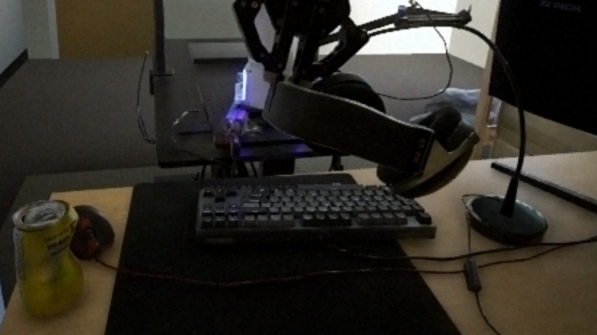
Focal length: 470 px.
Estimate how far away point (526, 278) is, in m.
0.65
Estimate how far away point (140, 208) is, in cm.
75.5
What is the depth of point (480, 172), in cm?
94.0
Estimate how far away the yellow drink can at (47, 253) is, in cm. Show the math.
Actual size ≈ 12.9 cm
Edge pixels: (43, 200), (53, 313)
Size in the image = √((53 − 43)² + (313 − 200)²) = 113 px
Distance from the camera = focal length × actual size / size in the image = 470 × 12.9 / 113 = 53.7 cm
